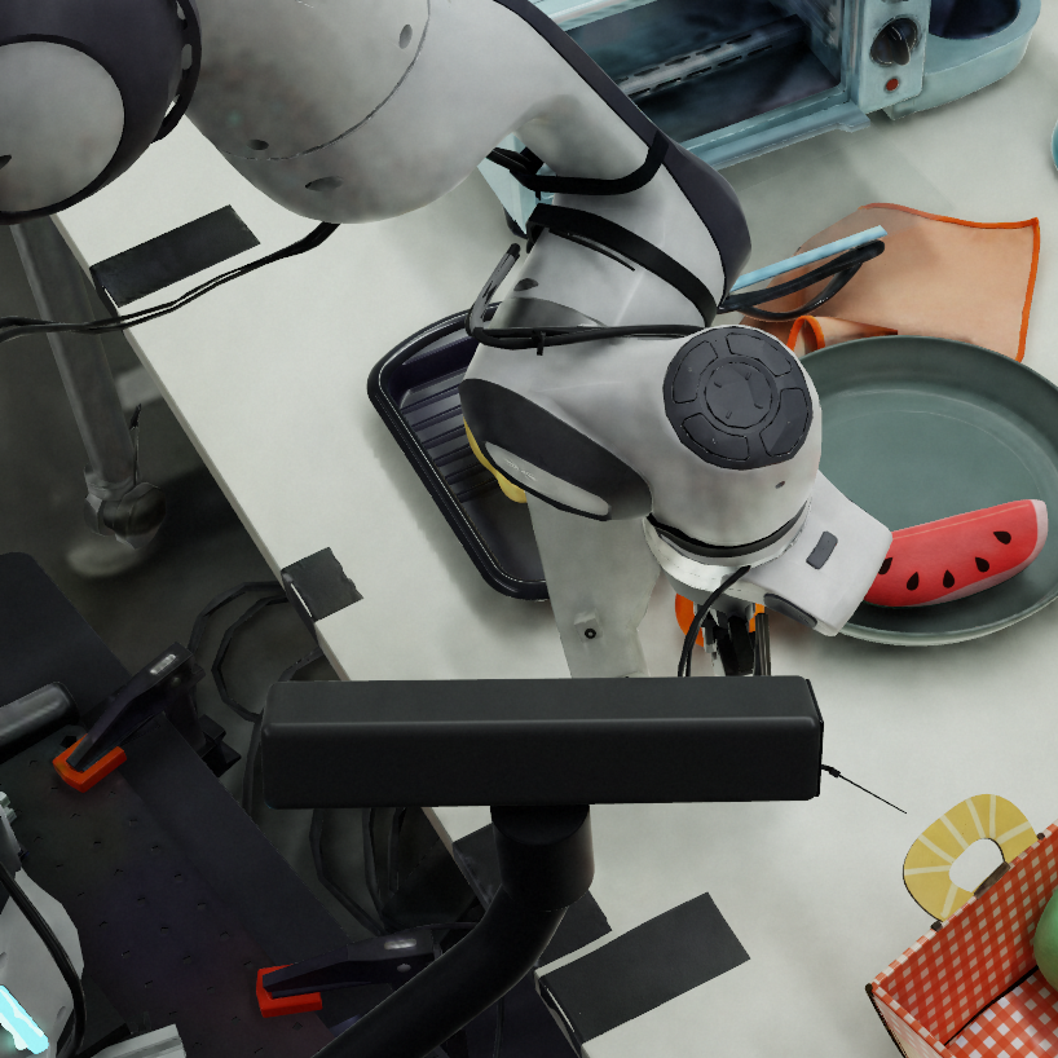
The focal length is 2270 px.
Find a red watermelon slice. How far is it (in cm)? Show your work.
Pixel: (975, 567)
Endpoints: (945, 517), (965, 598)
Span in pixels = √((965 − 945)² + (598 − 517)²) = 83 px
Actual span ≈ 5.2 cm
Distance = focal length × actual span ÷ span in pixels = 2270 × 5.2 ÷ 83 = 142.2 cm
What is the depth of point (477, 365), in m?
1.10
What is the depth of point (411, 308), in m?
1.58
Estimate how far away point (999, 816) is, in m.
1.19
